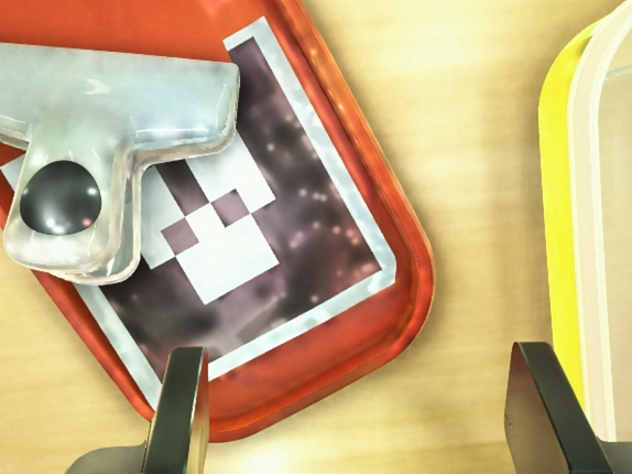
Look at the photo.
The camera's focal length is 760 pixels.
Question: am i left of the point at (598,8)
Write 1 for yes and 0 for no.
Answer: 1

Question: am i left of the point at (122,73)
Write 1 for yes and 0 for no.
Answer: 0

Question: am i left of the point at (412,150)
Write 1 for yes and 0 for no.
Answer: 1

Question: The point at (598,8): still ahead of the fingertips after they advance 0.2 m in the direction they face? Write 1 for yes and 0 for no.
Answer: 0

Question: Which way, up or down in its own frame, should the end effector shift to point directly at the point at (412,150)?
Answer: up

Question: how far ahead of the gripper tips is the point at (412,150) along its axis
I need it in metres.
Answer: 0.116 m

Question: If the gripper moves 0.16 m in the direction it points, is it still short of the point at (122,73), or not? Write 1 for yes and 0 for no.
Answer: 0

